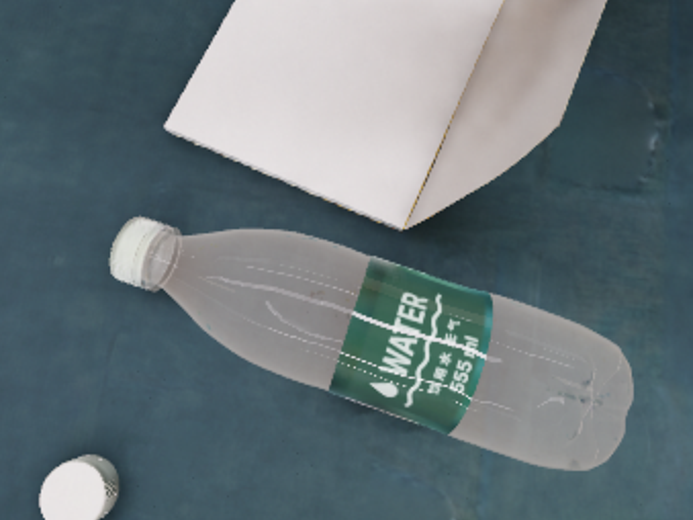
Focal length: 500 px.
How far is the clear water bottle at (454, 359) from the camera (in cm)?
20.8
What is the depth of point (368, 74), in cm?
28.5
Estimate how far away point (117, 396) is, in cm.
25.3
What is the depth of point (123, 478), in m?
0.245
